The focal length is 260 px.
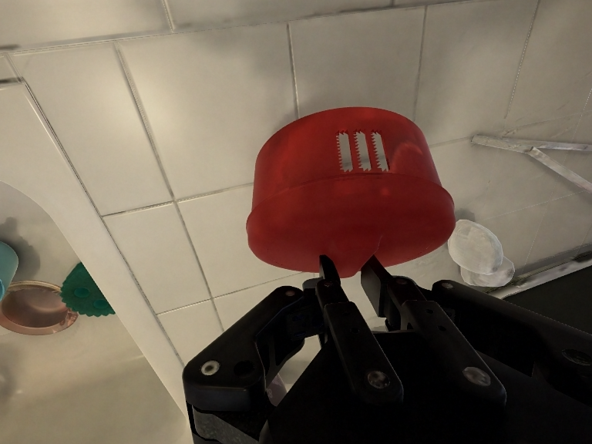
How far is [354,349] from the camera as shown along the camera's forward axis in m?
0.075

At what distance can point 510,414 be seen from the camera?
0.063m

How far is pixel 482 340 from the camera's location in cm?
11.1

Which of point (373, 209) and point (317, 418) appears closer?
point (317, 418)

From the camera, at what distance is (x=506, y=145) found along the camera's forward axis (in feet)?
0.829

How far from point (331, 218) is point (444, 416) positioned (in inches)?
3.00

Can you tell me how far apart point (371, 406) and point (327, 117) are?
121mm

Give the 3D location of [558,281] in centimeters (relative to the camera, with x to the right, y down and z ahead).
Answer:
(36.4, 8.3, 36.5)

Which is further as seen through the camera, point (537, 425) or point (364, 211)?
point (364, 211)

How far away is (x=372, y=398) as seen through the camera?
0.200 feet

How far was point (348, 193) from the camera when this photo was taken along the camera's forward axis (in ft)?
0.365

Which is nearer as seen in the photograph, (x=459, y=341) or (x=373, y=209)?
(x=459, y=341)

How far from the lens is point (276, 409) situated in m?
0.067

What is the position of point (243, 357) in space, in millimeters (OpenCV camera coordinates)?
(-16, 41, 80)

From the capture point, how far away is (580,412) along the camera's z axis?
2.47 inches

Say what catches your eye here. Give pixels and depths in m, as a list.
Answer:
- red plastic container (370,215): 0.117 m
- thin metal bar (516,144): 0.249 m

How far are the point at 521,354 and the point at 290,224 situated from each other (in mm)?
106

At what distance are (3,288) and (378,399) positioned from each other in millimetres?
490
